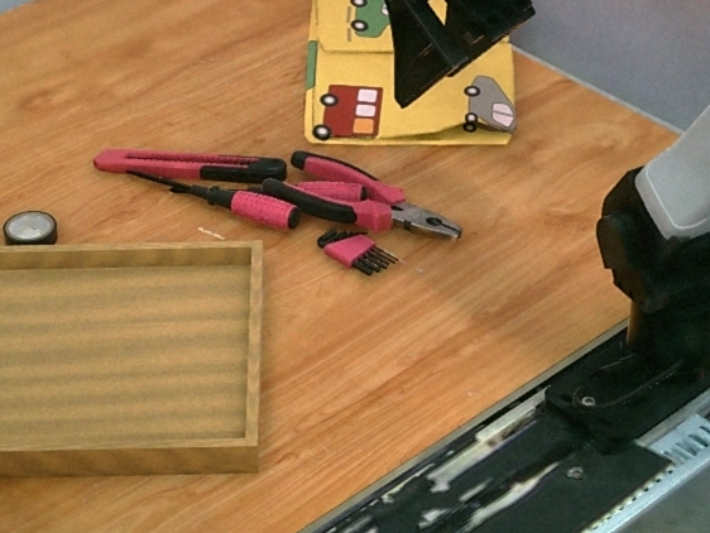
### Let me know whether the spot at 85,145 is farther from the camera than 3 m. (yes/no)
No

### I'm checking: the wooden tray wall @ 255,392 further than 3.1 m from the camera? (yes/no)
No

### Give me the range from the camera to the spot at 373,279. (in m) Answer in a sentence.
The spot at 373,279 lies at roughly 1.45 m from the camera.

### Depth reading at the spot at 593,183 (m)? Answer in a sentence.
The spot at 593,183 has a depth from the camera of 1.55 m.

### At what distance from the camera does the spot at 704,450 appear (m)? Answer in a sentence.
The image puts the spot at 704,450 at a depth of 1.30 m.

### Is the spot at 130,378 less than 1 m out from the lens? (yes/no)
No

